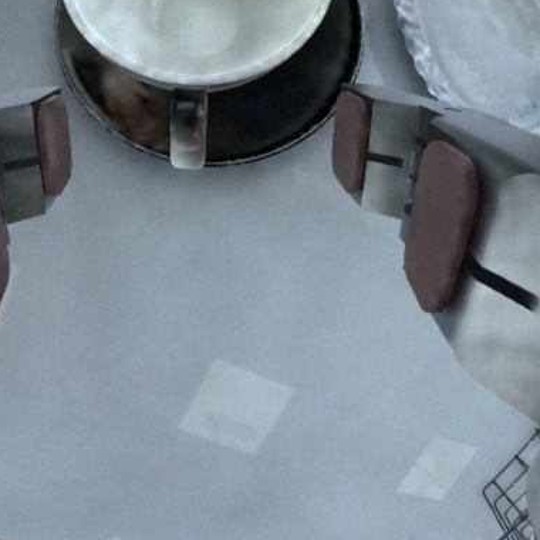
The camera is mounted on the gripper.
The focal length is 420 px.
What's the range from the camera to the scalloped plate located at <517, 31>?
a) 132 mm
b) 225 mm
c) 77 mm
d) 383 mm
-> b
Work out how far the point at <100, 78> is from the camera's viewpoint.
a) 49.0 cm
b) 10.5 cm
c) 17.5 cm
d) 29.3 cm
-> c
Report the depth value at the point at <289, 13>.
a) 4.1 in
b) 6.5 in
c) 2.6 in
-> b
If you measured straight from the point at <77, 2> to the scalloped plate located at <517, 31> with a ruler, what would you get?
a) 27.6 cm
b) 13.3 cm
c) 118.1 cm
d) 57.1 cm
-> a
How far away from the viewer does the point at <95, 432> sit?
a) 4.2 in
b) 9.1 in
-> b
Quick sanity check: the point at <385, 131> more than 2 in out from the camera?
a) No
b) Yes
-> b
